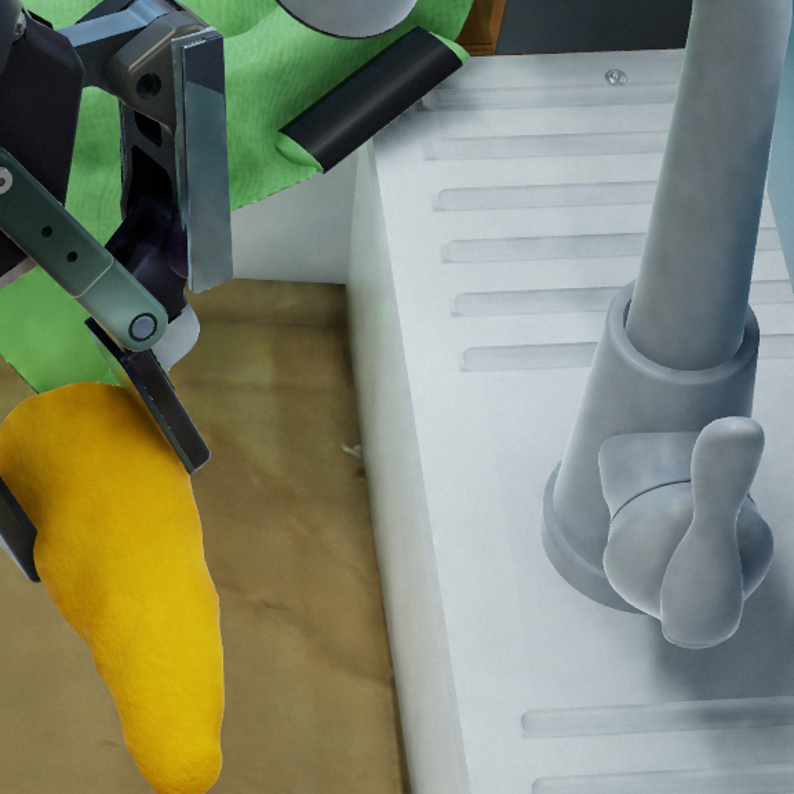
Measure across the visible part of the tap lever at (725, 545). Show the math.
Real size ≈ 3.1 cm
Edge pixels: (665, 485), (762, 581)
Size in the image = sqrt((762 - 665)^2 + (581 - 485)^2) = 136 px
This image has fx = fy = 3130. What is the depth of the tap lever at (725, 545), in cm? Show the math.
Depth = focal length * real size / size in the image = 3130 * 3.1 / 136 = 71.3 cm
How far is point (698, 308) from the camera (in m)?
0.673
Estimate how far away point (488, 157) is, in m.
0.834
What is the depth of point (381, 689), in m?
0.845
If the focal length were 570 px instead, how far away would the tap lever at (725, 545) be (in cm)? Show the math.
Depth = focal length * real size / size in the image = 570 * 3.1 / 136 = 13.0 cm
